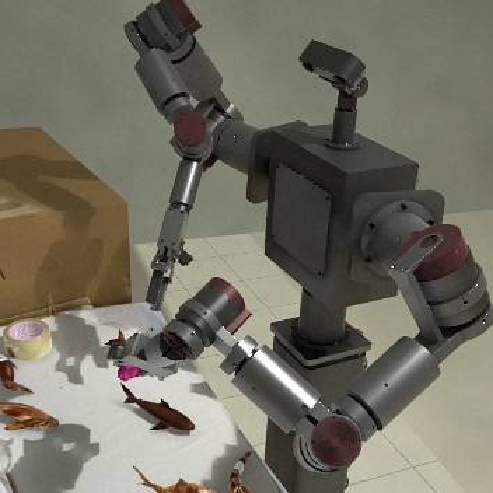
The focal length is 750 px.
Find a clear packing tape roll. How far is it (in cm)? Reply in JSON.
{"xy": [21, 339], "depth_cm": 175.6}
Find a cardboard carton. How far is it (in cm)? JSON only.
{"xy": [27, 254], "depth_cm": 177.5}
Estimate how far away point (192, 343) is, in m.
1.006
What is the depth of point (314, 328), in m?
1.592
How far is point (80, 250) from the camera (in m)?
1.832
